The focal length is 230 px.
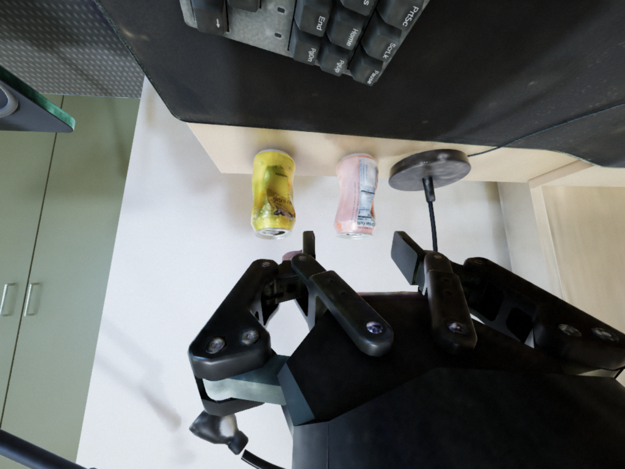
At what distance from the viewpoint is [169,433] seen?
0.600 m

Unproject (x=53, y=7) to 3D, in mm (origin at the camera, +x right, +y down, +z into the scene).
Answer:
(-922, -809, 808)

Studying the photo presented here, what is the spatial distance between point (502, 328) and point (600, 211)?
548 mm

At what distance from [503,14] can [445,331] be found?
21.6 cm

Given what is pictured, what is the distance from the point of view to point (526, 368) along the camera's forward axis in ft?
0.212

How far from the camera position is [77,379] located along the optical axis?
3.150ft

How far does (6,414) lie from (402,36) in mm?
1730

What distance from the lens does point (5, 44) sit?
36.82 inches

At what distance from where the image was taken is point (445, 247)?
0.759m

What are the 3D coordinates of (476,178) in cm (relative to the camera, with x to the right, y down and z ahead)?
(30.9, -10.5, 42.8)

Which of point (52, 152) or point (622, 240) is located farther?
point (52, 152)

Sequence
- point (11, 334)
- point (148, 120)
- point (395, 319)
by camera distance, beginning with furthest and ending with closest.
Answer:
1. point (11, 334)
2. point (148, 120)
3. point (395, 319)

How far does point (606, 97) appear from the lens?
0.227m

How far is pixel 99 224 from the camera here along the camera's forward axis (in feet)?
3.526

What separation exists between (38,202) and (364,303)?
1.644 m

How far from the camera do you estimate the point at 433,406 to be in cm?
3.5

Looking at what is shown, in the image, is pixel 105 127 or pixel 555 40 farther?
pixel 105 127
